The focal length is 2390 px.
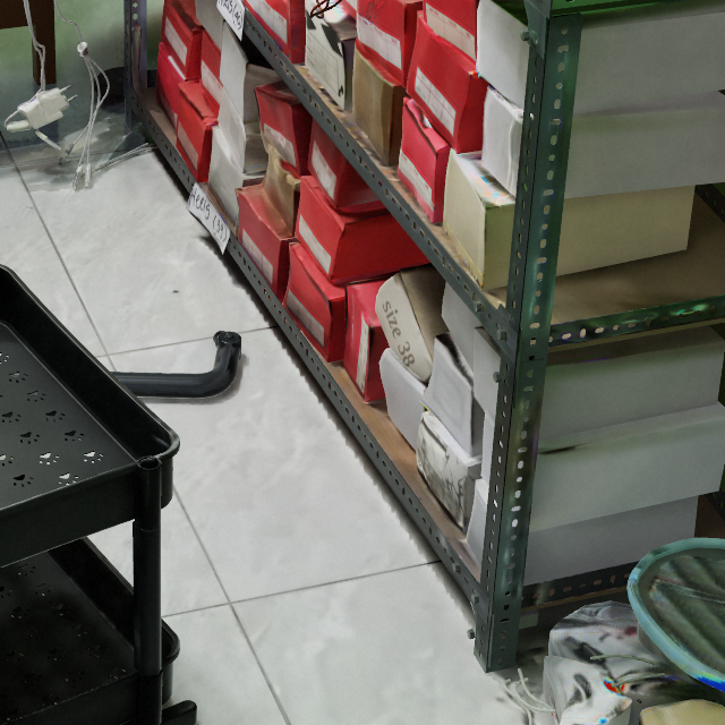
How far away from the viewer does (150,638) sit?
286.9 cm

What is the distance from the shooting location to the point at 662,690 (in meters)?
2.914

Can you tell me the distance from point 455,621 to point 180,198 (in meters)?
1.145

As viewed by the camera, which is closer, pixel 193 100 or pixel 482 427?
pixel 482 427

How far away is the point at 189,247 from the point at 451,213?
0.979 m

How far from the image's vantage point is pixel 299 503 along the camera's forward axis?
133.04 inches

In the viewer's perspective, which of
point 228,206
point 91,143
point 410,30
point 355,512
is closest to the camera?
point 410,30

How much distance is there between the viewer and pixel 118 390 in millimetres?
2865

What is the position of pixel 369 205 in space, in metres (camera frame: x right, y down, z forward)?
(0.011, -0.228, 3.476)

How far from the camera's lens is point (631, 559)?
315.4 cm

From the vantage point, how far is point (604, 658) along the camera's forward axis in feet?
9.770

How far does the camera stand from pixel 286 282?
11.962 ft

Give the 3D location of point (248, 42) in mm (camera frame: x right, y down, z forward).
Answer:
(-175, -492, 3669)

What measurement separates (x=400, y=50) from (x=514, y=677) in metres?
0.829

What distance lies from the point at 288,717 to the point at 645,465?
0.557 meters

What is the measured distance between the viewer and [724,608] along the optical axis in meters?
2.961

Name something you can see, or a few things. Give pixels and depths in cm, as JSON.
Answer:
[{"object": "black handle bar", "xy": [190, 383], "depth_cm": 355.4}, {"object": "metal shelving rack", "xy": [692, 301], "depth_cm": 288.9}]

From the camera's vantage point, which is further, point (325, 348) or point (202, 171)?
point (202, 171)
